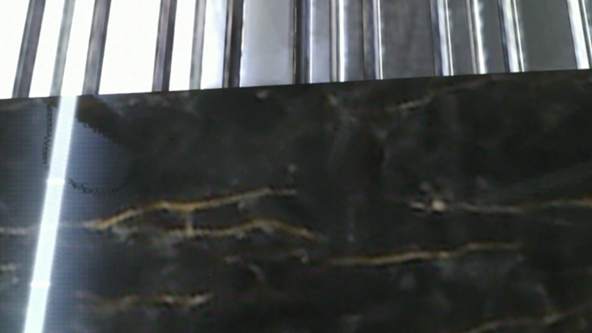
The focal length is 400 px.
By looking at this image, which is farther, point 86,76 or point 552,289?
point 86,76

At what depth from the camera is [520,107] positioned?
0.22 meters

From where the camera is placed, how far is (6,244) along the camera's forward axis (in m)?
0.20

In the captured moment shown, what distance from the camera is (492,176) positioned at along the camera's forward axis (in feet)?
0.69

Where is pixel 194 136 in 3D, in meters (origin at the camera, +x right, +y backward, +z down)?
(-0.056, -0.217, -0.017)

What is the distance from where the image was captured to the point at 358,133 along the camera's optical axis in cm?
21.7

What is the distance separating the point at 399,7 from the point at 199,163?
14.8 cm

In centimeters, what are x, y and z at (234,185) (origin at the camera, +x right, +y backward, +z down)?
(-3.3, -21.1, 1.0)

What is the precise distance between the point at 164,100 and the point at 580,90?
0.23m

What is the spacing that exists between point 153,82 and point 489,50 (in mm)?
193

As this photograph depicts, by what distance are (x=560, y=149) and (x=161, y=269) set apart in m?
0.22

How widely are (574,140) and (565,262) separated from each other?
65 mm

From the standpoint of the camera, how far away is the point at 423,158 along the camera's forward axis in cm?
21.4

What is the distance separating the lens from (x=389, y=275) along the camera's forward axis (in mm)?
201

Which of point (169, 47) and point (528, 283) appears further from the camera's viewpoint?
point (169, 47)

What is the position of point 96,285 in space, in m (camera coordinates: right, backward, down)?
(-0.101, -0.200, 0.060)

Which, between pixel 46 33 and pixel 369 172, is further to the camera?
pixel 46 33

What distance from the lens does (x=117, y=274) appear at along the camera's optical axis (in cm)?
20.1

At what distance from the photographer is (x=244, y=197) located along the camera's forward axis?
210 millimetres

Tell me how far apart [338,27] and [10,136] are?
195 mm

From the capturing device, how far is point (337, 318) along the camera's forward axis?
196 millimetres
